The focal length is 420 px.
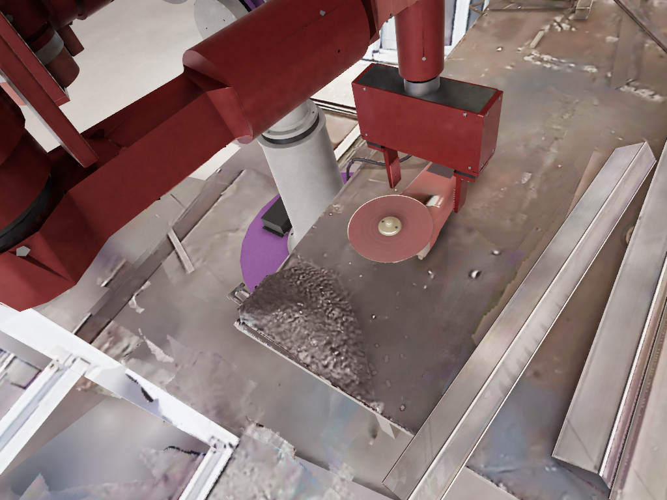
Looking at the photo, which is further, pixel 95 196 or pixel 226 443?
pixel 226 443

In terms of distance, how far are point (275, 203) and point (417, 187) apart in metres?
0.821

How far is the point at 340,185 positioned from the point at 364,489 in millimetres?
799

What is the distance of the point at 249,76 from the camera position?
0.743 feet

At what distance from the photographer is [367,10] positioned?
0.910ft

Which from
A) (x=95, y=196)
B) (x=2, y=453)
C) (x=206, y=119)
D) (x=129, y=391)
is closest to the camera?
(x=95, y=196)

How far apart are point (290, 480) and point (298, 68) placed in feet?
3.888

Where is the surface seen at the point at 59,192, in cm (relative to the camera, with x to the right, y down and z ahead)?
(-12.9, -2.7, 19.9)

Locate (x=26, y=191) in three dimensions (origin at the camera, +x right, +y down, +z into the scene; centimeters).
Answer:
(-12.4, -2.4, 17.1)

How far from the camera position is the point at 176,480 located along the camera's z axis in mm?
1225

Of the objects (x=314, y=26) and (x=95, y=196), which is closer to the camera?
(x=95, y=196)

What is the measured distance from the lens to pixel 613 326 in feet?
1.526

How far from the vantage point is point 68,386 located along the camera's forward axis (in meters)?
0.813

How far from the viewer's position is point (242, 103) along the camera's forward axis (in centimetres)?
22.7

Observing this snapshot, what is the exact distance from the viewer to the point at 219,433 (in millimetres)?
1177

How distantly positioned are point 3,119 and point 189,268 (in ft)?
5.312

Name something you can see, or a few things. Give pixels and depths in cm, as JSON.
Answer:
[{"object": "red angle grinder", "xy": [385, 234], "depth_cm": 51.9}, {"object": "long grey metal strip", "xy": [625, 171], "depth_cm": 56.5}]

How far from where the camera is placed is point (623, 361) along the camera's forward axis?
0.433 meters
